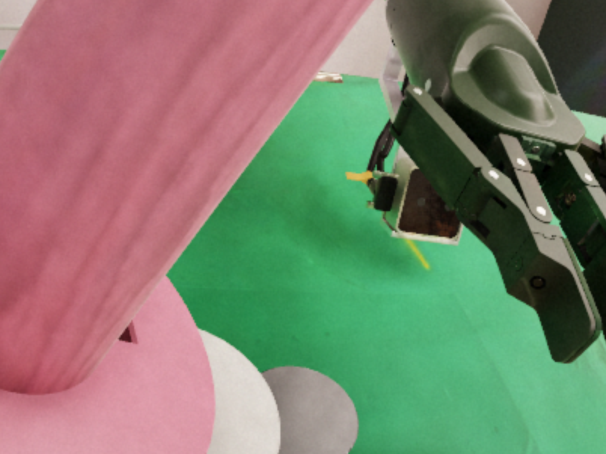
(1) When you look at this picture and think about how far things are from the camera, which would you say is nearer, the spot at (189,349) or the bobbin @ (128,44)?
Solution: the bobbin @ (128,44)
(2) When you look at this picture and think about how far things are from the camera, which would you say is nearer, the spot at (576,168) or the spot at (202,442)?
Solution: the spot at (202,442)
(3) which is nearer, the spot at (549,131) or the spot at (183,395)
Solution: the spot at (183,395)
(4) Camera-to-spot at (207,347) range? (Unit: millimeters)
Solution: 108mm
